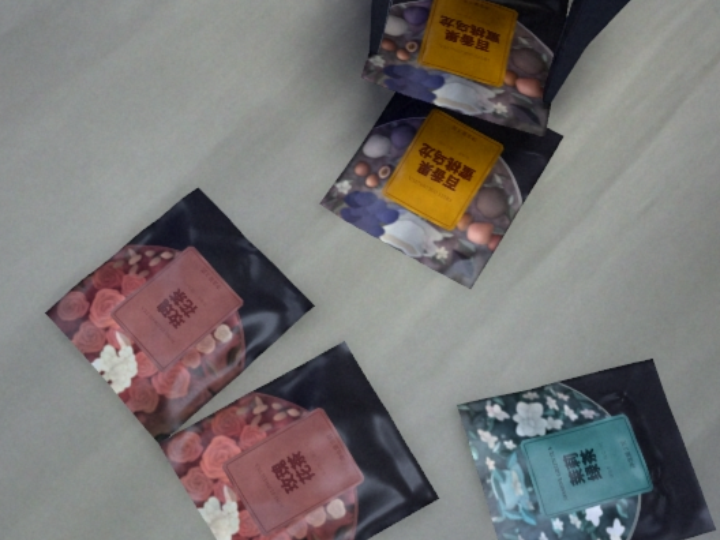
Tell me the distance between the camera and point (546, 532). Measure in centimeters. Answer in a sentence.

I'd say 61.4 cm.

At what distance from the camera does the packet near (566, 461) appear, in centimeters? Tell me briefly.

About 62.2 cm.

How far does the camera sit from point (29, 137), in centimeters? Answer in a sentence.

I'd estimate 67.1 cm.

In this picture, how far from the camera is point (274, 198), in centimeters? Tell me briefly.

Roughly 66.6 cm from the viewpoint.

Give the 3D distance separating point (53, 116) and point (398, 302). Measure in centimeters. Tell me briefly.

About 18.6 cm apart.

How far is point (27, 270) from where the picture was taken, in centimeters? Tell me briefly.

Looks like 64.7 cm.

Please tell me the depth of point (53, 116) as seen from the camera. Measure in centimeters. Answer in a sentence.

That's 67.5 cm.

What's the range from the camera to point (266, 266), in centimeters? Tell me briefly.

Estimated at 65.0 cm.

